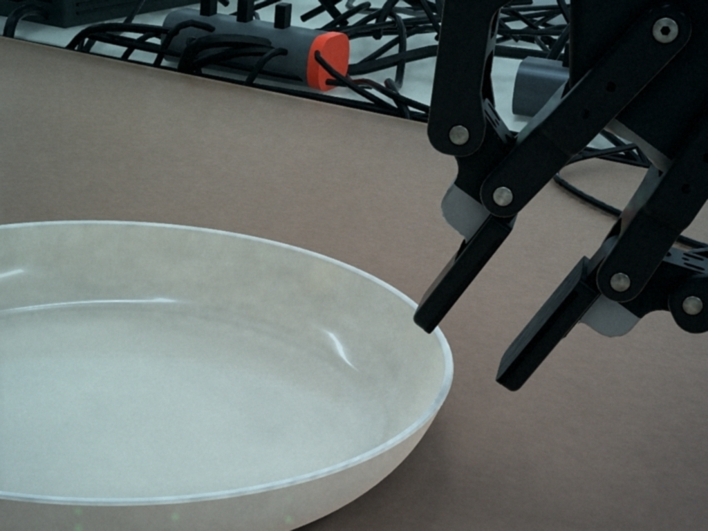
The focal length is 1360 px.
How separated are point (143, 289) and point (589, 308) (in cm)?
19.0

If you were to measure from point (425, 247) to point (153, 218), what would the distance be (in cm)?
11.9

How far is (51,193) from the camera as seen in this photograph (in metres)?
0.610

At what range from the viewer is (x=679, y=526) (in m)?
0.380

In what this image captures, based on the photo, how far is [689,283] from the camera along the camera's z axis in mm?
341

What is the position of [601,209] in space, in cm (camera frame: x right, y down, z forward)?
(12.0, -2.7, 65.8)

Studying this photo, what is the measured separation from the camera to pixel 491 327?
50.7cm

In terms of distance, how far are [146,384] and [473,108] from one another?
151 millimetres

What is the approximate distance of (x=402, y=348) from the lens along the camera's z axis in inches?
17.11

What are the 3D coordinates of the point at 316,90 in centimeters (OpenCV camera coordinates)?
(-2.4, -11.3, 87.6)

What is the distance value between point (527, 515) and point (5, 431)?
0.151 meters

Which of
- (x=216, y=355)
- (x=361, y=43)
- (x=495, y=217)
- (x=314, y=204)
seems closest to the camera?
(x=495, y=217)

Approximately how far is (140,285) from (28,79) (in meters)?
0.366

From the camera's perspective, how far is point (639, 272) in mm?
341

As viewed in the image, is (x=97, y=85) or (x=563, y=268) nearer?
(x=563, y=268)

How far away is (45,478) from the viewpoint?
1.202 ft

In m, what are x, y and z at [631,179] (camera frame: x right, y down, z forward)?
(0.147, -0.046, 0.719)

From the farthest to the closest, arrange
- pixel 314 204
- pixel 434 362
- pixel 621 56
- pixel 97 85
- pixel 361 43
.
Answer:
pixel 361 43
pixel 97 85
pixel 314 204
pixel 434 362
pixel 621 56

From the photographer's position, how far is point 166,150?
693 mm

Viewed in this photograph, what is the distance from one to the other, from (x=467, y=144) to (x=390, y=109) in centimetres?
49.3

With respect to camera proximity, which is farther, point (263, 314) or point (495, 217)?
point (263, 314)

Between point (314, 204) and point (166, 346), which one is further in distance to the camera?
point (314, 204)

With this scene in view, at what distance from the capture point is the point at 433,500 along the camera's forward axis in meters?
0.381
